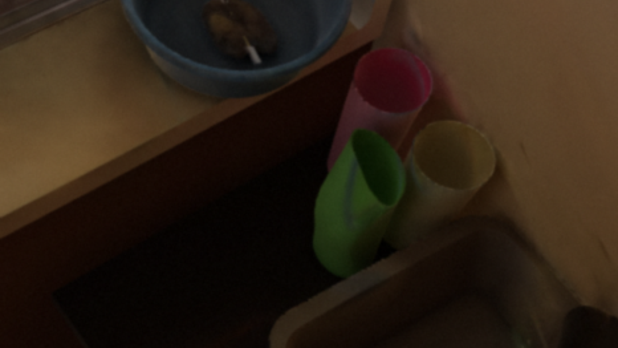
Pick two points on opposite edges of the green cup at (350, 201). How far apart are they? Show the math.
True span ≈ 7.8 cm
Edges: (321, 188), (389, 218)
Span in pixels = √((389 − 321)² + (218 − 188)²) = 74 px
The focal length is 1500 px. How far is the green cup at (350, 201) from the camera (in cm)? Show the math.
Distance = focal length × true span ÷ span in pixels = 1500 × 7.8 ÷ 74 = 158.1 cm
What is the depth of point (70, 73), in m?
1.509
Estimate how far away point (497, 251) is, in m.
1.612
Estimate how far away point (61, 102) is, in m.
1.484
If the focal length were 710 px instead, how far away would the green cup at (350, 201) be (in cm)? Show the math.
Distance = focal length × true span ÷ span in pixels = 710 × 7.8 ÷ 74 = 74.8 cm
